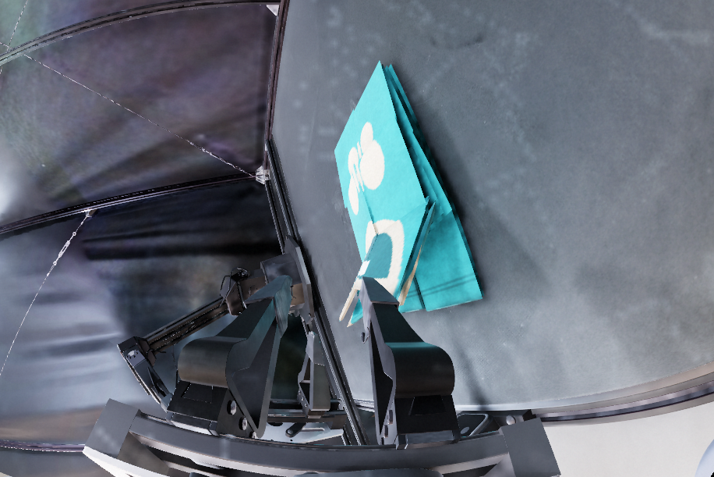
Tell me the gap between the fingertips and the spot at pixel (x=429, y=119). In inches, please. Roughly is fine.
6 in
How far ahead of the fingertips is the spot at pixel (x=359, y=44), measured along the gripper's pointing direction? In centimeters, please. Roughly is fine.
22 cm
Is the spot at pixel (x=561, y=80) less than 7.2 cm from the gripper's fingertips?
nope
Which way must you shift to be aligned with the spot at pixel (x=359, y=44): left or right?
right
